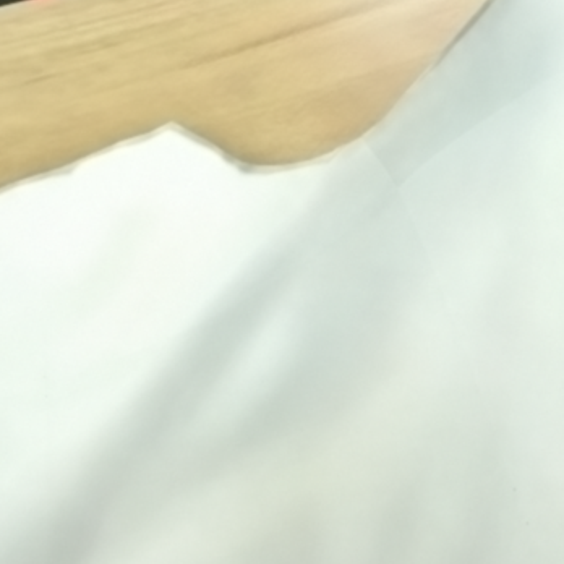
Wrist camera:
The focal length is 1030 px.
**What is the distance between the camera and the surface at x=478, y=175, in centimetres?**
19.8 cm

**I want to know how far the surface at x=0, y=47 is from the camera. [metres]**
0.346 m

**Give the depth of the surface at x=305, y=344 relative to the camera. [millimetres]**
205 mm

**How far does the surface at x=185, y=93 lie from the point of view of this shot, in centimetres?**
32.1 cm

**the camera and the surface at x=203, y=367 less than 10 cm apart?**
no

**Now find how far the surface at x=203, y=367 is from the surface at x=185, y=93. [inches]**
5.0 in

